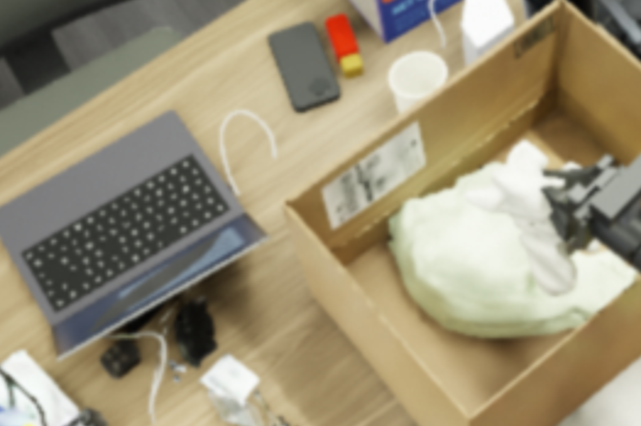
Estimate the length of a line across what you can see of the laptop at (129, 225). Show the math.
Actual size ≈ 31.3 cm
Edges: (27, 284), (220, 174)
Apparent size = √((220 - 27)² + (284 - 174)²) = 222 px
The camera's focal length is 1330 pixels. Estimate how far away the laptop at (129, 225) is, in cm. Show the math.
Depth = focal length · actual size / apparent size = 1330 · 31.3 / 222 = 187.5 cm
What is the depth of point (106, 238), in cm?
188.5
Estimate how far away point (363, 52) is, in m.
2.013
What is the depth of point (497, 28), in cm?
184.4
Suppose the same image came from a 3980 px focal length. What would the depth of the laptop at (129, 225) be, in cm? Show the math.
Depth = focal length · actual size / apparent size = 3980 · 31.3 / 222 = 561.1 cm
